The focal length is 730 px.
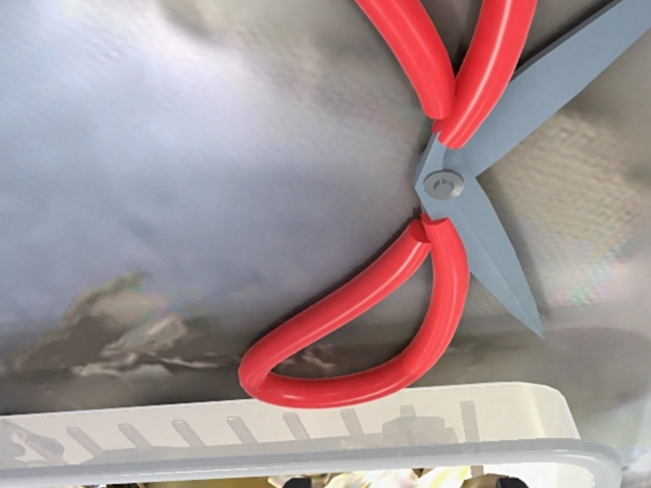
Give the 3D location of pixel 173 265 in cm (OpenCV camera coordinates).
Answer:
(-4.1, 0.6, 19.8)

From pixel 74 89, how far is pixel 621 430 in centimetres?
22.1

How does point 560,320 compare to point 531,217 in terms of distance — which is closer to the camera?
point 531,217

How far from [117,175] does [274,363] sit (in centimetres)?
7.8

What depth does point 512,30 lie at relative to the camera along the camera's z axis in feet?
0.403

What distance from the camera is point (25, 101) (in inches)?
6.08

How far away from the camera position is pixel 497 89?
0.438 ft

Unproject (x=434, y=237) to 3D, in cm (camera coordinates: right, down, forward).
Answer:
(2.6, -0.2, 16.9)

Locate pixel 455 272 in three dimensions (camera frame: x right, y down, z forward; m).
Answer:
(0.032, 0.007, 0.178)

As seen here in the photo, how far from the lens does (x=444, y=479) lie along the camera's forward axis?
0.230 meters

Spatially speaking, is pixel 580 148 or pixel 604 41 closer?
pixel 604 41

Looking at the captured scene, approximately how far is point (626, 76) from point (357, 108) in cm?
5.4

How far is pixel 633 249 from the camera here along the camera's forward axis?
0.183m

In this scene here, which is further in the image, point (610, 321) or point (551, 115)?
point (610, 321)

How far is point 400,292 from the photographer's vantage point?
0.202 m

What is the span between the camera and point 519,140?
14.9 centimetres

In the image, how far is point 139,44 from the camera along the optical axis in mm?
141

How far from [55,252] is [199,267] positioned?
0.038 metres

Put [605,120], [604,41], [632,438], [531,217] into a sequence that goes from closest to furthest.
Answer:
[604,41]
[605,120]
[531,217]
[632,438]

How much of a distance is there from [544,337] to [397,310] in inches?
1.69

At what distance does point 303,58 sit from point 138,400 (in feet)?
0.534

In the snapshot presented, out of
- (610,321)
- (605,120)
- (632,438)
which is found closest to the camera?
(605,120)

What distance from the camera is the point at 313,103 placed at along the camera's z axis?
0.151 m
